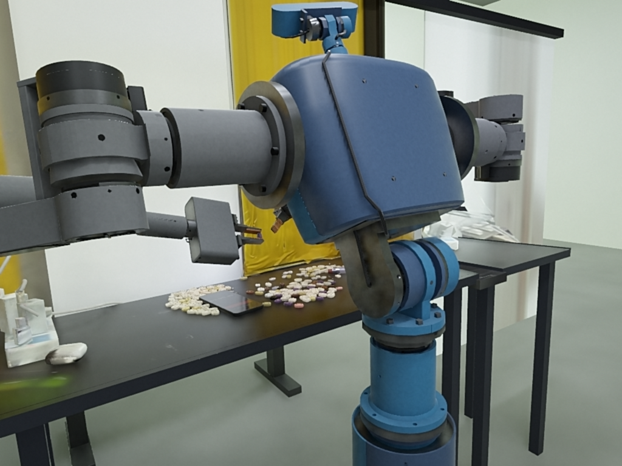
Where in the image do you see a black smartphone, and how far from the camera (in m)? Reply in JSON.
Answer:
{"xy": [228, 303], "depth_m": 0.941}

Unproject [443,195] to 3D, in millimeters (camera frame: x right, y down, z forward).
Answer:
(187, -53, 611)

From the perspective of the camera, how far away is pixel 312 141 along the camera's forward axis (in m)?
0.55

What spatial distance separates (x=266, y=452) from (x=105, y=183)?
1.43 metres

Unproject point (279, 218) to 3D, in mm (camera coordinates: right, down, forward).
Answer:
(-77, -35, 1043)

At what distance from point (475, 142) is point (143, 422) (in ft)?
5.64

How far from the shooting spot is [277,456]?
5.086 feet

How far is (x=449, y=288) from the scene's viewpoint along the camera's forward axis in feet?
2.13

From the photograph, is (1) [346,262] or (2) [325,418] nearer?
(1) [346,262]

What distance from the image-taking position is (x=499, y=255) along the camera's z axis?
1.33 meters

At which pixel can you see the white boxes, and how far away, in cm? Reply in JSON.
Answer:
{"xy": [19, 323], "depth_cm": 70.8}

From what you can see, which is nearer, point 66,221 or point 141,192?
point 66,221

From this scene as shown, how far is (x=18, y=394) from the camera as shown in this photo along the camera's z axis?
0.61m

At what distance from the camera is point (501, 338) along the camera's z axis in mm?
2457

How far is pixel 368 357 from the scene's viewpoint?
228.1 centimetres

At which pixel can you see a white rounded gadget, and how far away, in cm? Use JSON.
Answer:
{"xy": [58, 351], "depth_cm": 69.9}

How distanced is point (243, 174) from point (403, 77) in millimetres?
289

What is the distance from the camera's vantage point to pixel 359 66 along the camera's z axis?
1.930ft

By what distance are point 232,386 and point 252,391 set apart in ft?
0.37

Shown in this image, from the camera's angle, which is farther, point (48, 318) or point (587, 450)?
point (587, 450)
